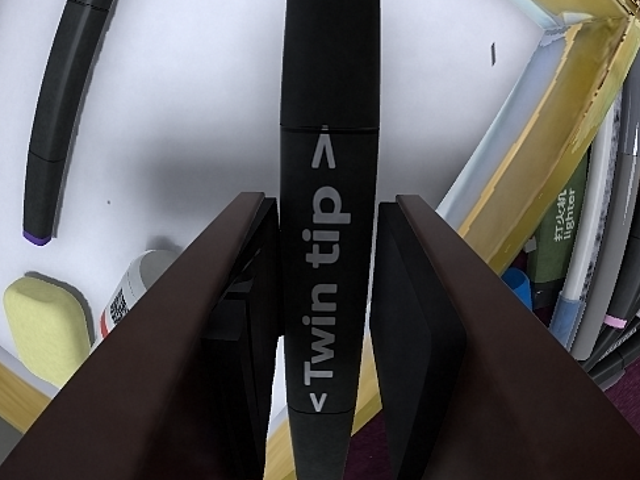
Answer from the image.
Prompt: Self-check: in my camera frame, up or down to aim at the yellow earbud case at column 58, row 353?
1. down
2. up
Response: 1

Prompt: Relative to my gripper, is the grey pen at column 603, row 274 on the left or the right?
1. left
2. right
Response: 2

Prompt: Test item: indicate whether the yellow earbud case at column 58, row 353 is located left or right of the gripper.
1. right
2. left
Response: 2

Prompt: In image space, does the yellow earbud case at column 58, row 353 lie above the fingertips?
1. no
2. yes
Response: 1

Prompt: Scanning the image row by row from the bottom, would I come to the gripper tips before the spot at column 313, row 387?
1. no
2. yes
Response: 1

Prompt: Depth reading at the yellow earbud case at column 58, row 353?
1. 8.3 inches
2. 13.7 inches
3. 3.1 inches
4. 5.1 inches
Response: 4

